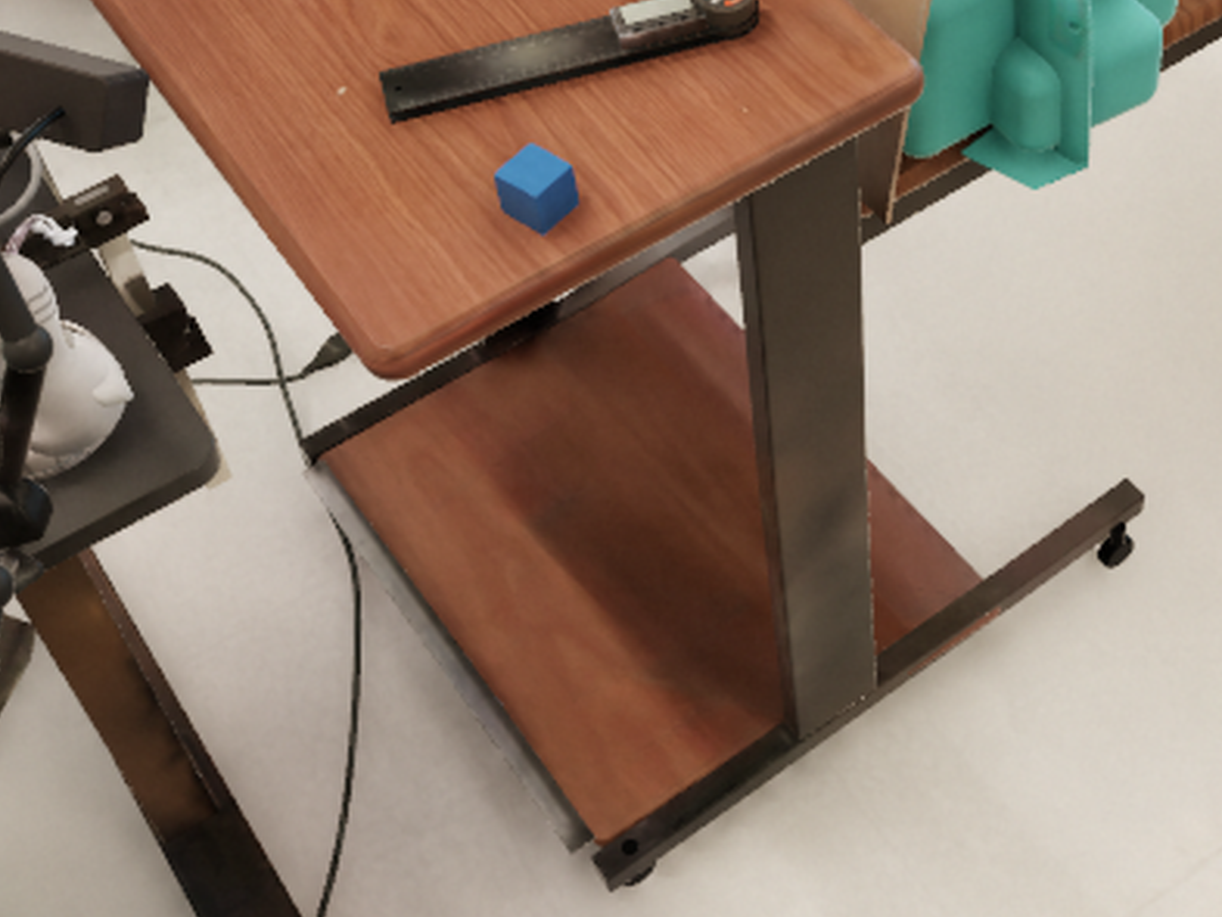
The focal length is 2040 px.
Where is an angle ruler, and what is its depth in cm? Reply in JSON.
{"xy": [732, 7], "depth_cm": 113.1}
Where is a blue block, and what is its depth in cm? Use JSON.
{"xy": [536, 172], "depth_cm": 105.0}
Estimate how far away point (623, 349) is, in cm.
191.0
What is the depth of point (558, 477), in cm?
182.2
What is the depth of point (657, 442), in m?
1.839
